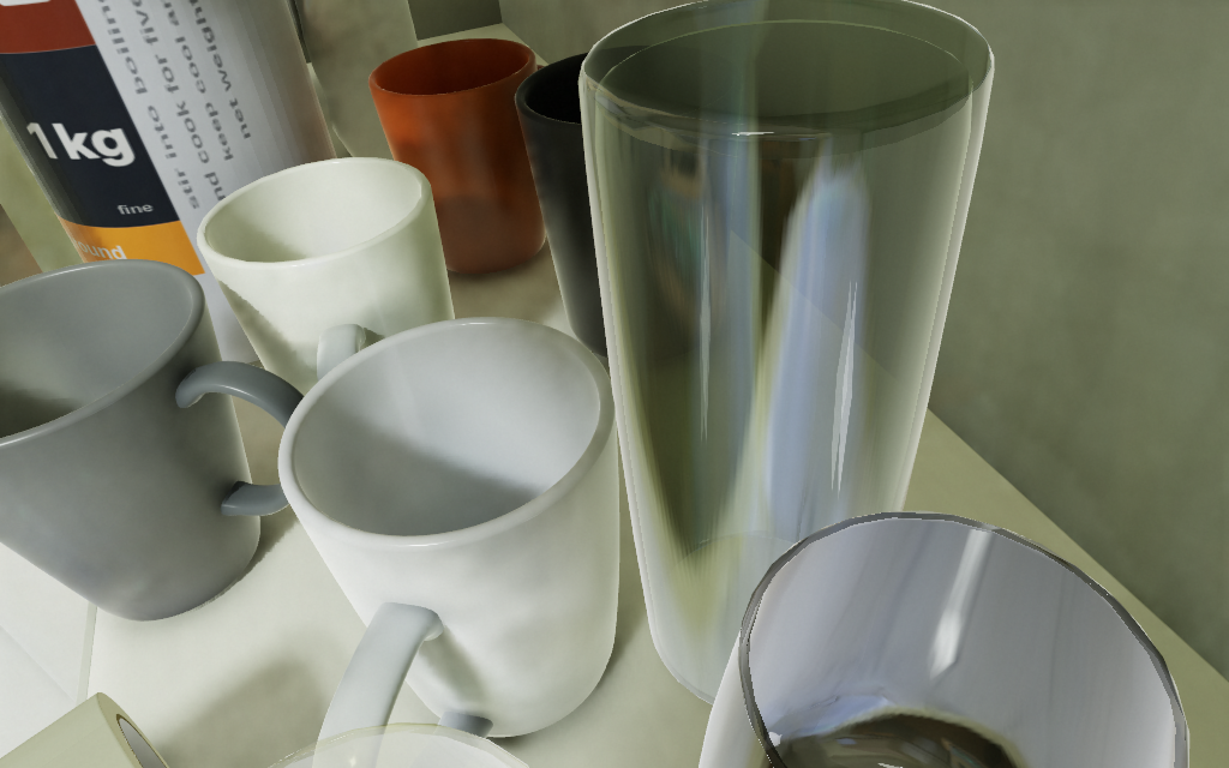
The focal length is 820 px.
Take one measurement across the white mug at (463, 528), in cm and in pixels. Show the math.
True span ~ 7.2 cm
Edges: (308, 535), (619, 522)
Apparent span = sqrt((619 - 308)**2 + (535 - 522)**2) = 311 px
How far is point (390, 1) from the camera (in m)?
0.499
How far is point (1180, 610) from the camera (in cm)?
24.1
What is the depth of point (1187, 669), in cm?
23.6
